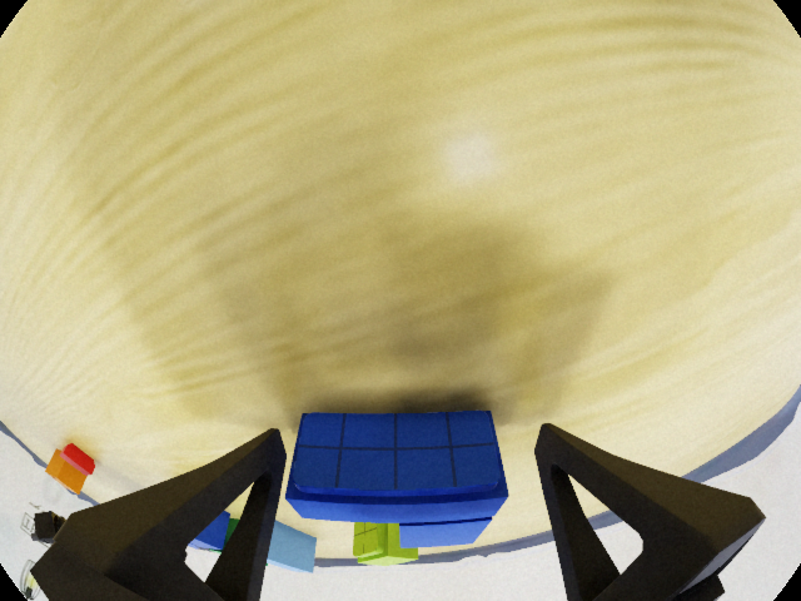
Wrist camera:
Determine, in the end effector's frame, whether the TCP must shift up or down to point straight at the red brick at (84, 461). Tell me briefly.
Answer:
Go down.
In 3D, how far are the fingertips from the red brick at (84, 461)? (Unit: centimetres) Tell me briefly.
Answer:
Close to 29.0 cm.
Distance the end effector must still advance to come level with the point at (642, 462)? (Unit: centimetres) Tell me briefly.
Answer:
3.0 cm forward.
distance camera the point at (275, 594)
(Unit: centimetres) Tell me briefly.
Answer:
Somewhere near 24.8 cm.
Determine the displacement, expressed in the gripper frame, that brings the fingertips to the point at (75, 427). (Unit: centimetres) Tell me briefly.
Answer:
About 23.3 cm left, 5.1 cm down and 2.0 cm forward.
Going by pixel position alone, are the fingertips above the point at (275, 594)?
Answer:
Yes.
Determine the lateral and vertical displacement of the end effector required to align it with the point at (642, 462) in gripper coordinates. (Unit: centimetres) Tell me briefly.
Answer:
Move 15.1 cm right and 6.8 cm down.
